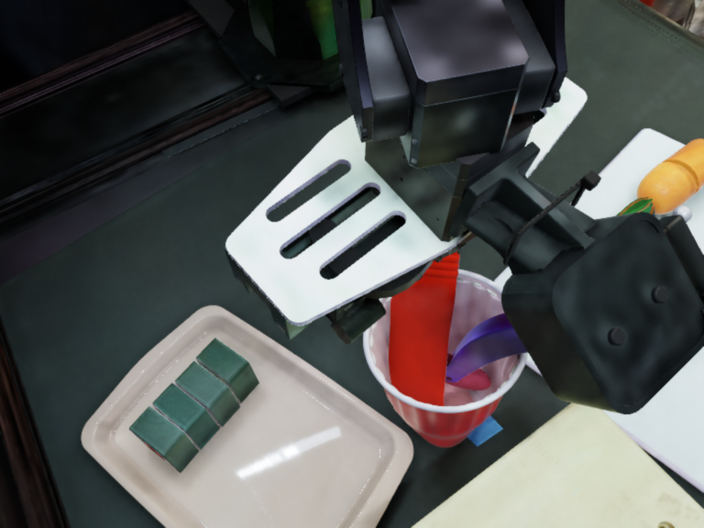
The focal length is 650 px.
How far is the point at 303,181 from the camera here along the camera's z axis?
0.238m

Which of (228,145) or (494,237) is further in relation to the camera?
(228,145)

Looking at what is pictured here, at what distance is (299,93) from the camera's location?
674 mm

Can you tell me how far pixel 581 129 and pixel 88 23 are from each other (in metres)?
0.582

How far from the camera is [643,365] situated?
0.188m

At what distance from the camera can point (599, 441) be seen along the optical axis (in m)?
0.348

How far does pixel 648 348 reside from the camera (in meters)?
0.189

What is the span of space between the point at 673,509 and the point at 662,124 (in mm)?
421

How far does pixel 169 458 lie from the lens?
1.479ft

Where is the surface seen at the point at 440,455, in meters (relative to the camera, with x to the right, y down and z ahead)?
(0.063, 0.137, 0.464)

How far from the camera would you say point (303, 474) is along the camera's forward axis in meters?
0.463

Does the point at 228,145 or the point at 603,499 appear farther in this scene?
the point at 228,145

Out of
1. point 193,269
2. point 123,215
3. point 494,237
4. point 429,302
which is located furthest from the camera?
point 123,215

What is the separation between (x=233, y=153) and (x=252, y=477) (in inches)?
13.31

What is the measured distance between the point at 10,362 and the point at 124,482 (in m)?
0.156

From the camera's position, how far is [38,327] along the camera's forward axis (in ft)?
1.856

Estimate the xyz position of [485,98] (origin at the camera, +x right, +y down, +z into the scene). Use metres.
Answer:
(0.034, -0.042, 0.165)
